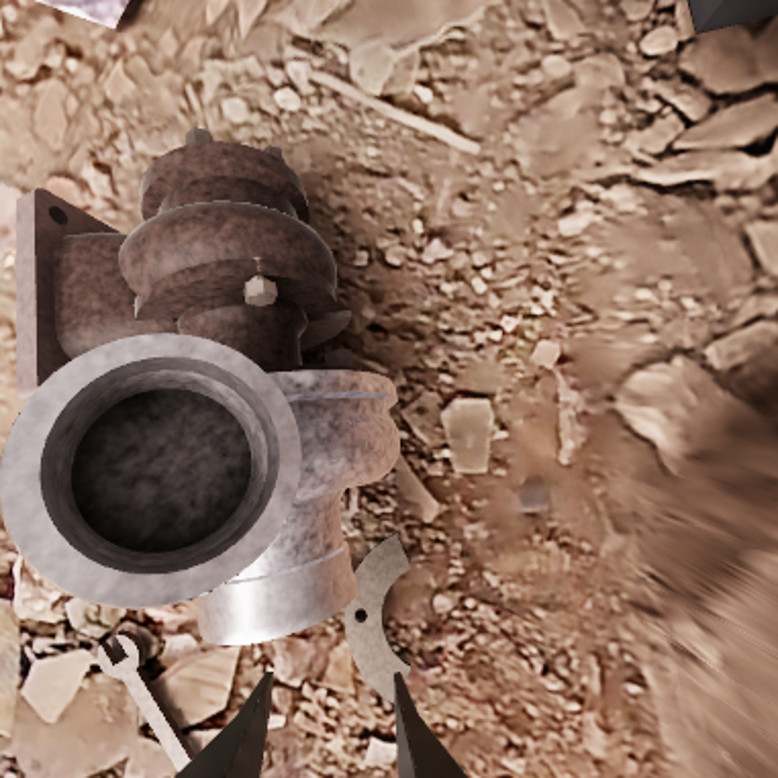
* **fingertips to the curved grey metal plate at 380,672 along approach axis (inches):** 1.8
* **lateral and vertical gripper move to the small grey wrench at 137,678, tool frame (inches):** 4.1 to the left, then 0.5 down
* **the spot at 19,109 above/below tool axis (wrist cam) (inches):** 11.9 up
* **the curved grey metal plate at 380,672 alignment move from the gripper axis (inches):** 0.9 to the right, then 0.5 down
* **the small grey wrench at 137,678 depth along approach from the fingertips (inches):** 1.7
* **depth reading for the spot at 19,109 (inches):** 8.9
